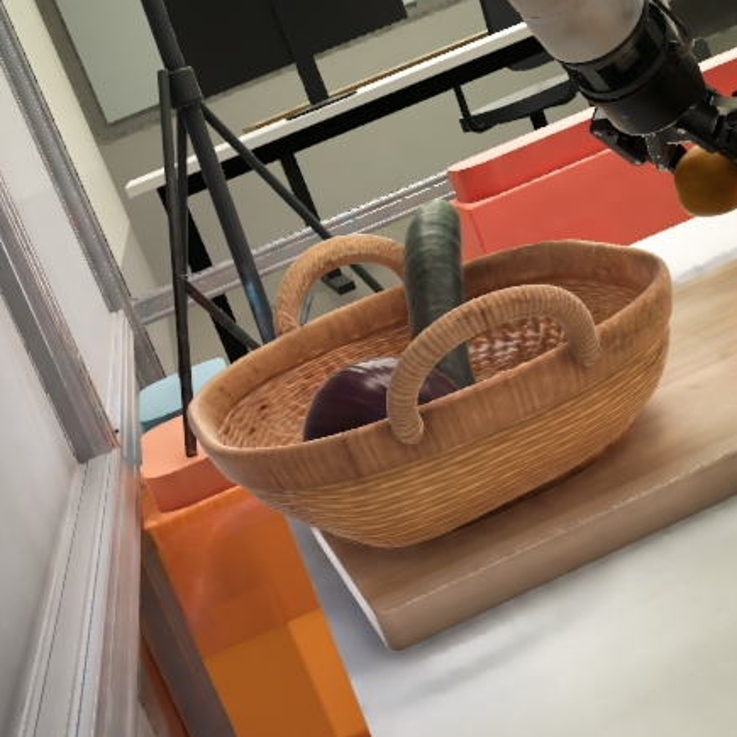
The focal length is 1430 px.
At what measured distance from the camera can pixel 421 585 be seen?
66.1 centimetres

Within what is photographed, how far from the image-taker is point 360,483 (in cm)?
66.8

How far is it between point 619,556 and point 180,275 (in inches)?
36.77

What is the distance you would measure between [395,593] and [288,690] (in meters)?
0.853

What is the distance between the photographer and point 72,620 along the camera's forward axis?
1046 mm

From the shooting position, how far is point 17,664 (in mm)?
936

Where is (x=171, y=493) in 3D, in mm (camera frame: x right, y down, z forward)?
(-198, 127, 1440)

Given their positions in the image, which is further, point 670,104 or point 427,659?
point 670,104

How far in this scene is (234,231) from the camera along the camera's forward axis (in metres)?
1.641

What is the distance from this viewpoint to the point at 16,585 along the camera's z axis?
103.2cm

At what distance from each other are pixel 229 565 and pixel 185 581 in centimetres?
4.7

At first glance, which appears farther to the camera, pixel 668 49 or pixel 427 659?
pixel 668 49

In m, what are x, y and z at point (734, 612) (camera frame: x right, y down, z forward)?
(0.145, 0.097, 0.563)

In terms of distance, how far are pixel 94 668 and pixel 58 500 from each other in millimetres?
473

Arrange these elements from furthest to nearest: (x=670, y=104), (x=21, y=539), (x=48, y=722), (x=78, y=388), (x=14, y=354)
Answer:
(x=78, y=388), (x=14, y=354), (x=21, y=539), (x=670, y=104), (x=48, y=722)

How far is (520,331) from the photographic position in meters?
0.963

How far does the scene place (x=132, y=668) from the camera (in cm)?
104.6
